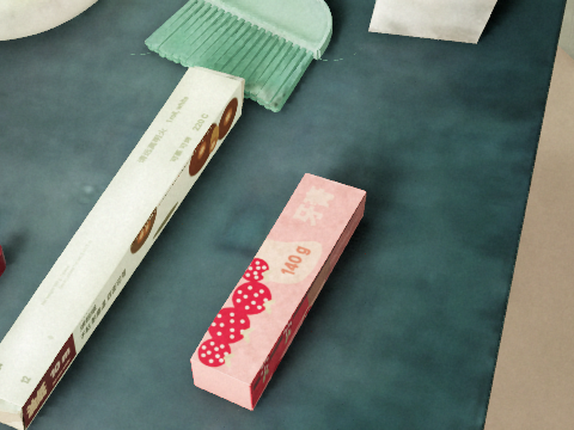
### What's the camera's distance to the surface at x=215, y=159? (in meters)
It's about 1.40 m away.

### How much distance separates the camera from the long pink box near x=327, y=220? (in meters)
Roughly 1.32 m.

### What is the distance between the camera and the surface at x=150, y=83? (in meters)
The camera is 1.44 m from the surface at x=150, y=83.

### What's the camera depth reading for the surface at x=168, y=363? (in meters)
The surface at x=168, y=363 sits about 1.29 m away.

